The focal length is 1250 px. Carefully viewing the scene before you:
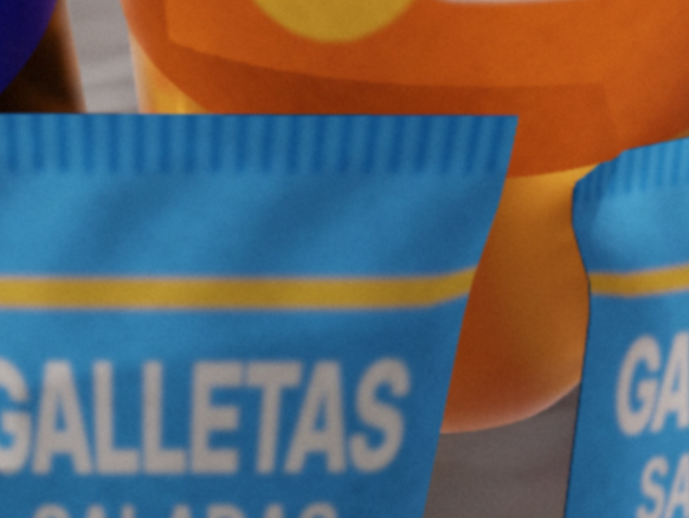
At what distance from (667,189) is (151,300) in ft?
0.230

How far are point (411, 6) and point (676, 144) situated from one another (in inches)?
1.70

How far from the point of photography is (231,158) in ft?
0.476

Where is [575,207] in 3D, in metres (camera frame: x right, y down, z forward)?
(0.031, -0.007, 0.171)

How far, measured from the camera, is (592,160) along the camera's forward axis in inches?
6.58

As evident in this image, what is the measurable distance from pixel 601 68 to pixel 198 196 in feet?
0.169

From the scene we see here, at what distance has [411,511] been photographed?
6.37 inches

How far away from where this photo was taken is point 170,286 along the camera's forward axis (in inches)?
5.75

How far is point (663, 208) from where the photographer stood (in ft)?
0.553

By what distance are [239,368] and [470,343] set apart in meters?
0.054

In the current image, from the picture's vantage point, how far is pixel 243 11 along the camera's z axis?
156 mm

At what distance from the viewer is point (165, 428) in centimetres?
15.2

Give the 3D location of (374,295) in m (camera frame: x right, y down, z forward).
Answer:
(0.004, 0.004, 0.147)

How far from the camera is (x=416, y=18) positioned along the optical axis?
5.80 inches
